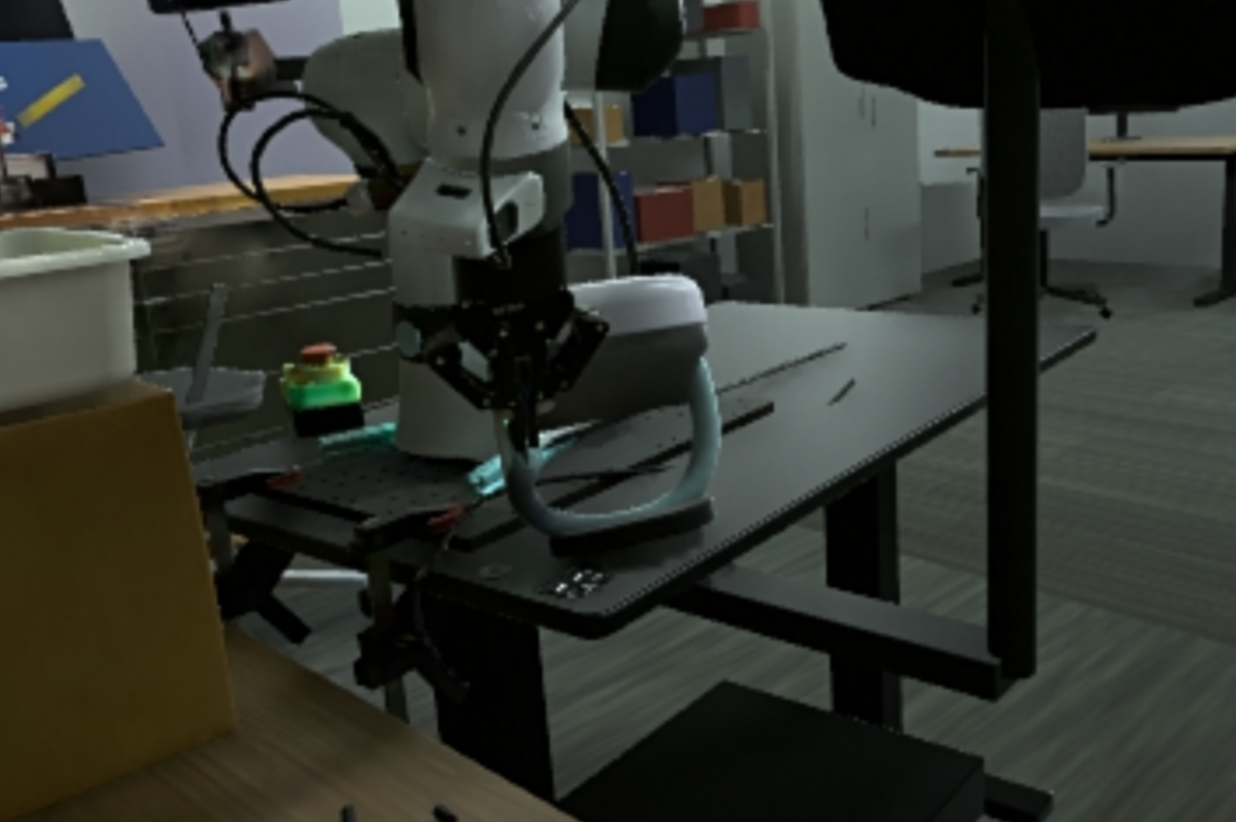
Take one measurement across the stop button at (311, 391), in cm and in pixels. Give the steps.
True size: about 7.9 cm
Edges: (284, 397), (356, 383)
Size in the image = sqrt((356 - 284)^2 + (397 - 383)^2) = 73 px
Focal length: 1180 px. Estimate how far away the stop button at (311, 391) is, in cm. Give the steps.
Distance = focal length * true size / size in the image = 1180 * 7.9 / 73 = 127.7 cm
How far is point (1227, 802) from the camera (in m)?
1.84
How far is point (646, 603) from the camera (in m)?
0.86
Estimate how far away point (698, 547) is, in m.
0.93
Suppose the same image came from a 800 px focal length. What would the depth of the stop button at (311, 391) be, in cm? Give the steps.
Distance = focal length * true size / size in the image = 800 * 7.9 / 73 = 86.6 cm
